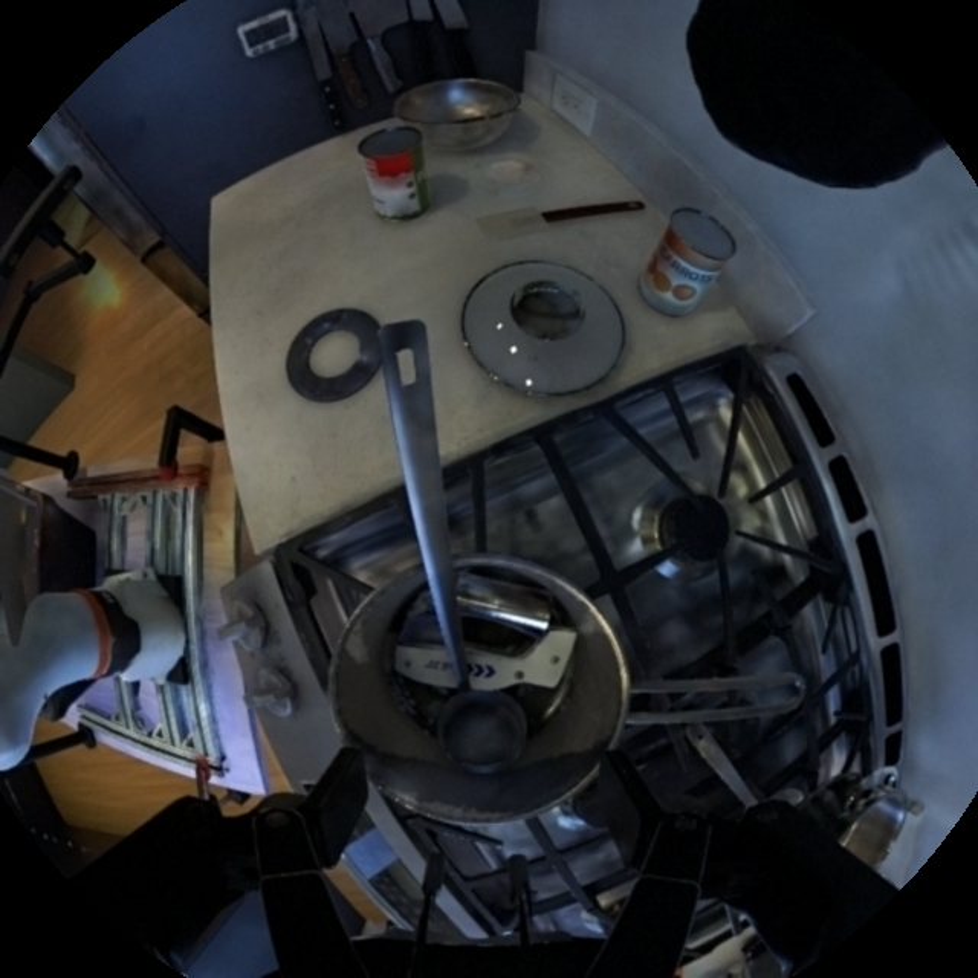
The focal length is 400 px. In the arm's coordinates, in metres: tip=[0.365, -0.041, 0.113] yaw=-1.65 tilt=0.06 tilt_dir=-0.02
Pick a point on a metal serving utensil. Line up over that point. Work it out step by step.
Metal serving utensil: pixel (477, 714)
Where the gripper would land: (487, 644)
Error right in the picture ≈ -0.008 m
Error up in the picture ≈ -0.057 m
Picture right, in the arm's axes = (cos(yaw), sin(yaw)) = (cos(-1.65), sin(-1.65)) = (-0.079, -0.997)
Picture up, in the arm's axes = (-sin(yaw), cos(yaw)) = (0.997, -0.079)
Move = error right * picture right + error up * picture up = -0.008 * (-0.079, -0.997) + (-0.057) * (0.997, -0.079) = (-0.056, 0.012) m
New position = tip + move = (0.365, -0.041) + (-0.056, 0.012) = (0.309, -0.029) m
Length of the move = sqrt((-0.056)^2 + 0.012^2) = 0.057 m
Lined up before moving (within 0.02 m)? 0.057 >= 0.02, so no
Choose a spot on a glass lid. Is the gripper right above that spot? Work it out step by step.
Glass lid: pixel (540, 320)
Where the gripper would land: (487, 644)
Error right in the picture ≈ 0.051 m
Error up in the picture ≈ 0.292 m
Picture right, in the arm's axes = (cos(yaw), sin(yaw)) = (cos(-1.65), sin(-1.65)) = (-0.079, -0.997)
Picture up, in the arm's axes = (-sin(yaw), cos(yaw)) = (0.997, -0.079)
Move = error right * picture right + error up * picture up = 0.051 * (-0.079, -0.997) + 0.292 * (0.997, -0.079) = (0.287, -0.074) m
New position = tip + move = (0.365, -0.041) + (0.287, -0.074) = (0.652, -0.115) m
Length of the move = sqrt(0.287^2 + (-0.074)^2) = 0.296 m
Lined up (within 0.02 m)? 0.296 >= 0.02, so no
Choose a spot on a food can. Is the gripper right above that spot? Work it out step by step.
Food can: pixel (685, 255)
Where the gripper would land: (487, 644)
Error right in the picture ≈ 0.192 m
Error up in the picture ≈ 0.345 m
Picture right, in the arm's axes = (cos(yaw), sin(yaw)) = (cos(-1.65), sin(-1.65)) = (-0.079, -0.997)
Picture up, in the arm's axes = (-sin(yaw), cos(yaw)) = (0.997, -0.079)
Move = error right * picture right + error up * picture up = 0.192 * (-0.079, -0.997) + 0.345 * (0.997, -0.079) = (0.329, -0.219) m
New position = tip + move = (0.365, -0.041) + (0.329, -0.219) = (0.694, -0.260) m
Length of the move = sqrt(0.329^2 + (-0.219)^2) = 0.395 m
Lined up (within 0.02 m)? 0.395 >= 0.02, so no
